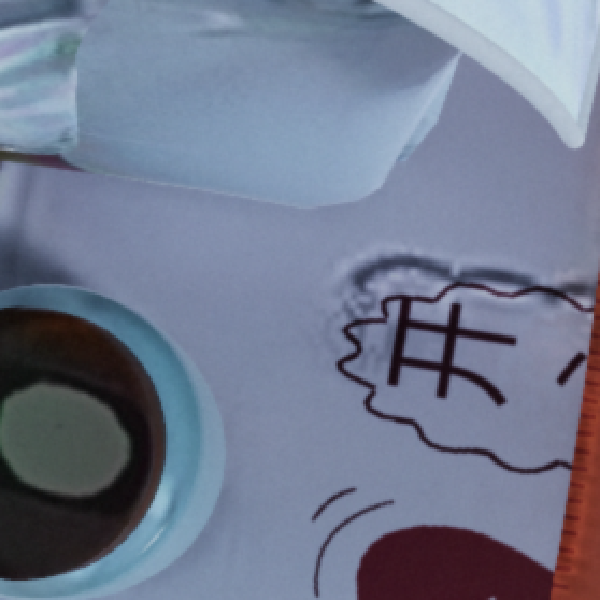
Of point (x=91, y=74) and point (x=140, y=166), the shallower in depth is point (x=91, y=74).
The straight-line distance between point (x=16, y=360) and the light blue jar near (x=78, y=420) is 26 mm.
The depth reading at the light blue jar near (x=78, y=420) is 295 mm.
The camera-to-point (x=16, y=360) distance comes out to 298 mm.
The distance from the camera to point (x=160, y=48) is 285 mm.
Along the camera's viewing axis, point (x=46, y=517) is 288 mm out.
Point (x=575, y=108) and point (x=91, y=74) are 144 mm apart.
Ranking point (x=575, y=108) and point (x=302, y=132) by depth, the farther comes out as point (x=302, y=132).
